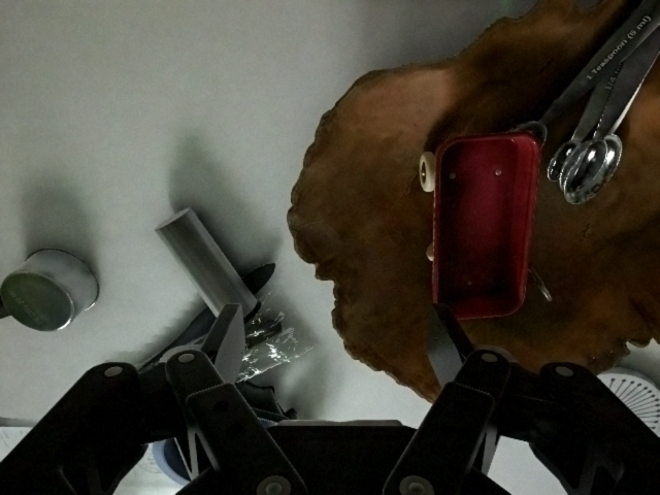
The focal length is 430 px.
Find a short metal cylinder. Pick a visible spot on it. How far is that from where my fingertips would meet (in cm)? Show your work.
Where the fingertips would meet: at (335, 315), depth ~ 17.8 cm
Short metal cylinder: at (47, 283), depth ~ 28.4 cm
Ahead = object depth - fingertip depth = 28.4 - 17.8 = 10.6 cm
Right of the fingertips ~ -18.7 cm
Down from the fingertips ~ -0.5 cm
Total distance = sqrt(ahead**2 + right**2 + down**2) = sqrt(10.6**2 + (-18.7)**2 + (-0.5)**2) = 21.5 cm
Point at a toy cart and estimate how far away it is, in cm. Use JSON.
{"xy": [488, 272], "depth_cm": 25.0}
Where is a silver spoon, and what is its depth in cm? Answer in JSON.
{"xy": [635, 56], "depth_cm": 20.0}
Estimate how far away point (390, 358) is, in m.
0.271
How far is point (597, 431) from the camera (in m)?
0.098
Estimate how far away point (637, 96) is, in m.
0.225
